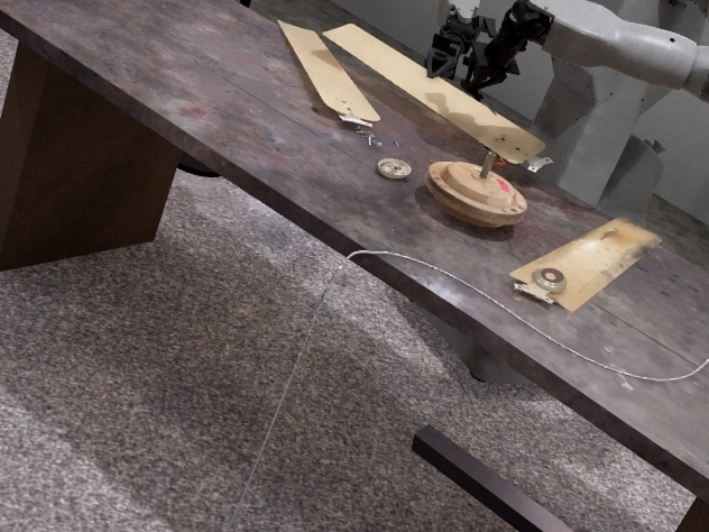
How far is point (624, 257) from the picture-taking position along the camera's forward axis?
7.573 ft

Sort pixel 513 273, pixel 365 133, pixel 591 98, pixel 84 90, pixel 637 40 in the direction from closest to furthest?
pixel 513 273 < pixel 637 40 < pixel 365 133 < pixel 84 90 < pixel 591 98

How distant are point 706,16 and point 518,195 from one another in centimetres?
71.9

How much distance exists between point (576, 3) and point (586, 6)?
0.78 inches

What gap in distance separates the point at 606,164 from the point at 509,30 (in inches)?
28.17

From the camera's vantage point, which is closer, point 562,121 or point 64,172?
point 64,172

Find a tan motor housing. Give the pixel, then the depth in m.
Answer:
[505, 204], 2.155 m

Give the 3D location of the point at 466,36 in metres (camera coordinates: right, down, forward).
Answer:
(0.258, -0.531, 2.752)

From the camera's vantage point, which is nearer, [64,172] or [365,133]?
[365,133]

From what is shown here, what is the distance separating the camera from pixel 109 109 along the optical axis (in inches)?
107.51

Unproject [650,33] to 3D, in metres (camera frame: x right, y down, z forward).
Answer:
(0.561, -0.441, 2.256)

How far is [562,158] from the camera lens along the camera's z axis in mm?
2909

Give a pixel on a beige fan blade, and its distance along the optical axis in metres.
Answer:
(370, 47), 2.689 metres

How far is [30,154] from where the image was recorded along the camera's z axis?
2.620 metres

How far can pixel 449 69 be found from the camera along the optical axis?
265.9cm

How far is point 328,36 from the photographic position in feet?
8.807

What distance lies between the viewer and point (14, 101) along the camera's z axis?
2.605 metres

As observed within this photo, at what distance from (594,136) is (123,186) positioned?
3.777 feet

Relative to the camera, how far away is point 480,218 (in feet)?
6.971
